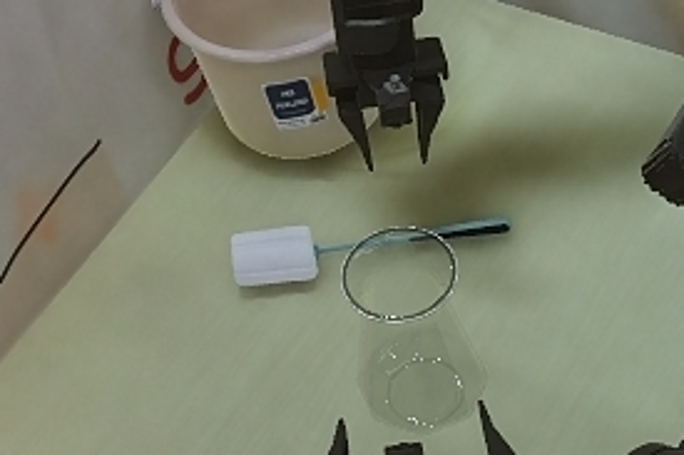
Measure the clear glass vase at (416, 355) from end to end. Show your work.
Actual span ~ 17.8 cm
Edges: (380, 228), (438, 432)
Span in the image = sqrt((438 - 380)**2 + (432 - 228)**2) = 212 px
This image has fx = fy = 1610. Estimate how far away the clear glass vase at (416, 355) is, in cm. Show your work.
Depth = focal length * actual span / span in the image = 1610 * 17.8 / 212 = 135.2 cm
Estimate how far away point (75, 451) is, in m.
1.399
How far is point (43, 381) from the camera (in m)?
1.458
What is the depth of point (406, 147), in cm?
155.2
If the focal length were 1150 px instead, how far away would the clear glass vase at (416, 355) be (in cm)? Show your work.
Depth = focal length * actual span / span in the image = 1150 * 17.8 / 212 = 96.6 cm
